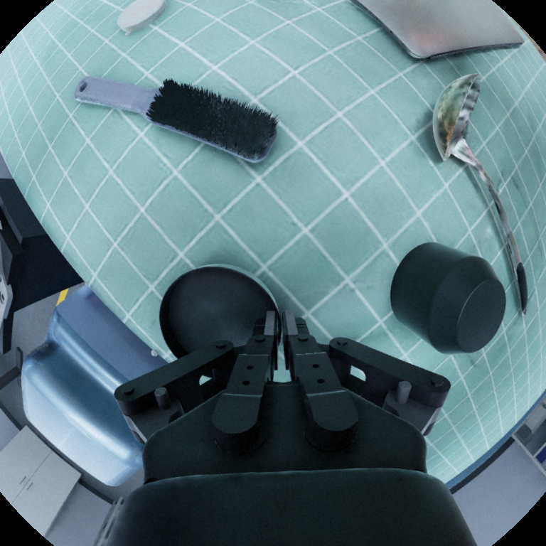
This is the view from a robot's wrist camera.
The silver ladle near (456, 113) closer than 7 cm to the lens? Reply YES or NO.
NO
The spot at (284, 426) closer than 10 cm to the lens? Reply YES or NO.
YES
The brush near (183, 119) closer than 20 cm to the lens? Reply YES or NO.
YES
